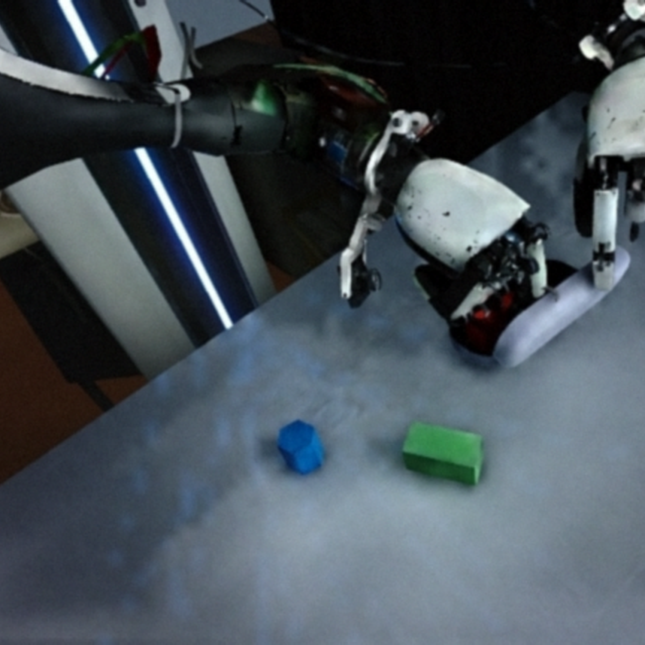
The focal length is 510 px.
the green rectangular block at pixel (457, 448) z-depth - 16 inches
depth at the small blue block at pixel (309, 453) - 16 inches
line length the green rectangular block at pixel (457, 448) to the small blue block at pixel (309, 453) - 5 inches
